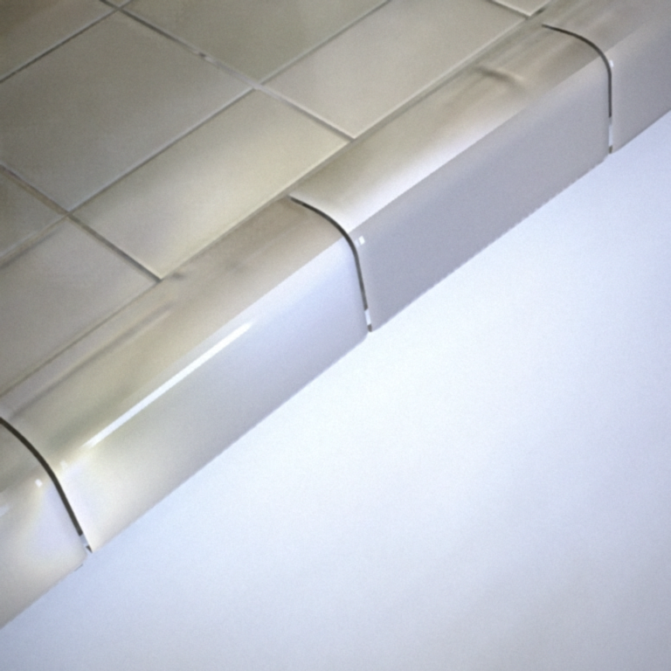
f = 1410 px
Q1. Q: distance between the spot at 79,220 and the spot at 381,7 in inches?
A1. 7.4

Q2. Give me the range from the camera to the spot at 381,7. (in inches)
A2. 26.7

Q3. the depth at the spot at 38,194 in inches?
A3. 24.4

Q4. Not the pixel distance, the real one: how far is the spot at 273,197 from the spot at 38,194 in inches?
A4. 4.2

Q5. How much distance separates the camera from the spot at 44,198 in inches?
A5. 24.3

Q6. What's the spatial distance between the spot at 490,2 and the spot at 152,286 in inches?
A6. 8.9

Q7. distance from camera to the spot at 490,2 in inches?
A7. 26.3

